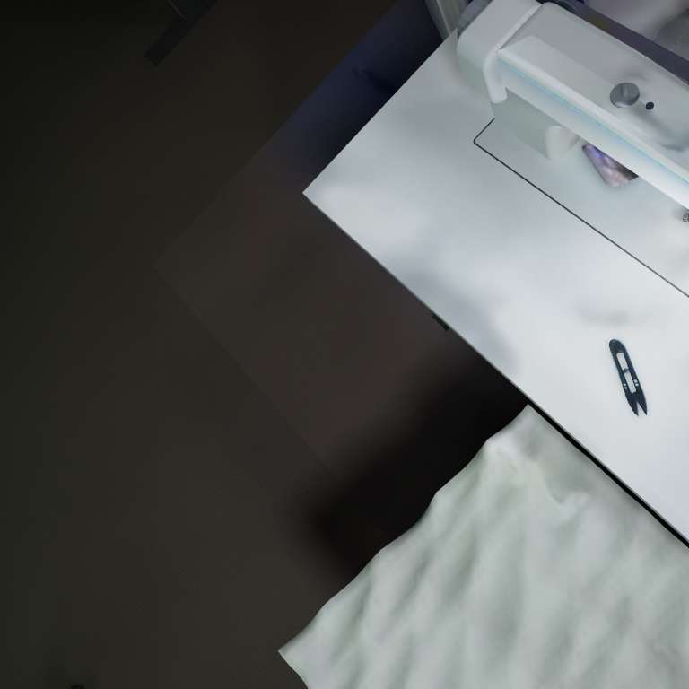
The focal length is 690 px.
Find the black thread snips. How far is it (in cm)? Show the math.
Pixel: (615, 345)
Endpoints: (612, 339), (638, 404)
Span in the image = sqrt((638 - 612)^2 + (404 - 339)^2) = 70 px
Physical span ≈ 9.9 cm
Depth = focal length * physical span / span in the image = 690 * 9.9 / 70 = 97.6 cm
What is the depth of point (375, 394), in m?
1.91
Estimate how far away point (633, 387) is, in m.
0.97
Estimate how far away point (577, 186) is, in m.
1.08
